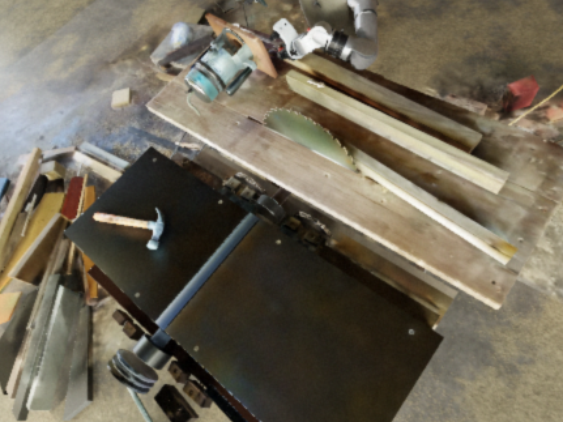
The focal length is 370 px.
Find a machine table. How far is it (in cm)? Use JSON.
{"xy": [160, 277], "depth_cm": 105.6}
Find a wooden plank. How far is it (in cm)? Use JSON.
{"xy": [426, 120], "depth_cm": 107.2}
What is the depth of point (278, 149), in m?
1.163
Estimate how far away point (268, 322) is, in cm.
94.3
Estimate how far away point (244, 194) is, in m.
1.169
